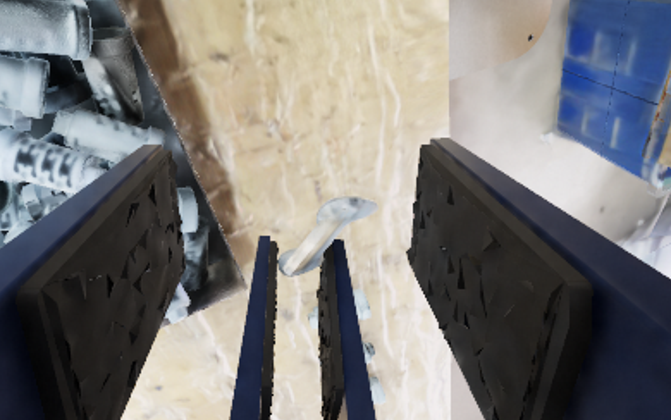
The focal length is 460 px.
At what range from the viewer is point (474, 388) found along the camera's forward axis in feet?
0.203

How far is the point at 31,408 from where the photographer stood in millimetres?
39

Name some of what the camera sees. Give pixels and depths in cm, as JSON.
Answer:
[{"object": "blue plastic crate", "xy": [618, 35], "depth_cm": 128.3}]

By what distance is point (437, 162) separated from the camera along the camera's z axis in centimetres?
7.8

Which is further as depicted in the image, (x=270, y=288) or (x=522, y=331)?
(x=270, y=288)

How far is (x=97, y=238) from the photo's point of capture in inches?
1.95

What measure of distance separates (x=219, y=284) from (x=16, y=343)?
0.551ft

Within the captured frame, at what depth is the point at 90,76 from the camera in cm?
14.2

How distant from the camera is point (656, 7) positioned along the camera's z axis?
3.832ft

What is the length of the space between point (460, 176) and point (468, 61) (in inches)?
35.25

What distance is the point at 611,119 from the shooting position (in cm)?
140.0

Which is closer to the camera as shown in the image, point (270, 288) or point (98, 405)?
point (98, 405)

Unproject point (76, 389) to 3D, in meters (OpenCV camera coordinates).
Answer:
(-0.027, 0.019, 0.044)

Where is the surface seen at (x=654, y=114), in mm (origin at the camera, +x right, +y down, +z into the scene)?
(783, -235, 1269)

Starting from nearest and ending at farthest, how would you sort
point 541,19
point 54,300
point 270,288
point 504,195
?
point 54,300, point 504,195, point 270,288, point 541,19

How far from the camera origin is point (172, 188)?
0.269 ft

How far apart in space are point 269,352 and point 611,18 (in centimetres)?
146.1
